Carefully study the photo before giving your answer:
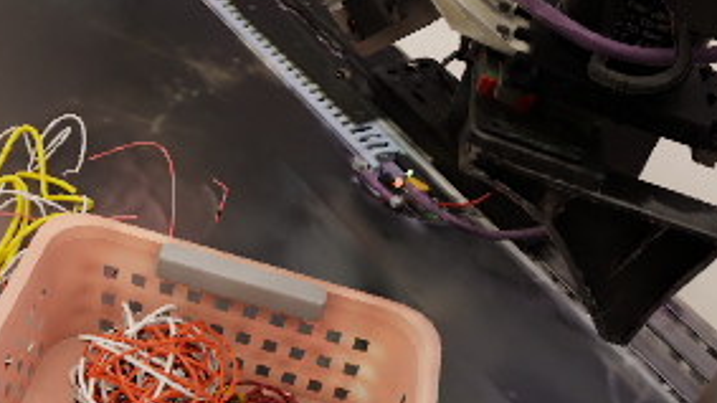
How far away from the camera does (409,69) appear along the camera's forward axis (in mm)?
856

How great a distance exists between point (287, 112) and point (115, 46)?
147 millimetres

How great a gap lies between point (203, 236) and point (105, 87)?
168 millimetres

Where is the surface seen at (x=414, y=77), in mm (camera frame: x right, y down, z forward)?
(44, -101, 855)

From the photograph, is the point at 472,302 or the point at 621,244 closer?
the point at 621,244

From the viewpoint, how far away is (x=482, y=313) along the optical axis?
2.311 feet

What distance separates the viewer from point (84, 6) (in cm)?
85.3

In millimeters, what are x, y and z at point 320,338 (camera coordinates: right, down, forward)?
(-21, 75, 577)

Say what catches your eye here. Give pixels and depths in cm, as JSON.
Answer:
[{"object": "orange-white wire ball", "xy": [143, 401], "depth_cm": 49.2}]

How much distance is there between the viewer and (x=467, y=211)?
2.568 ft

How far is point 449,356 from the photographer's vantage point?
2.184ft

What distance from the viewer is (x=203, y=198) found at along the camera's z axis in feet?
2.342

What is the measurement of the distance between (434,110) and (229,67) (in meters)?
0.168

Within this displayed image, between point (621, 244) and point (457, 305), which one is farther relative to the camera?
point (457, 305)

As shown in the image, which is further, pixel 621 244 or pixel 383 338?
pixel 383 338

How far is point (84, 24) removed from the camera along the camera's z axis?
0.834m

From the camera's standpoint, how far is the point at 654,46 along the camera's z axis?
15.12 inches

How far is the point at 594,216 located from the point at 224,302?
0.301 meters
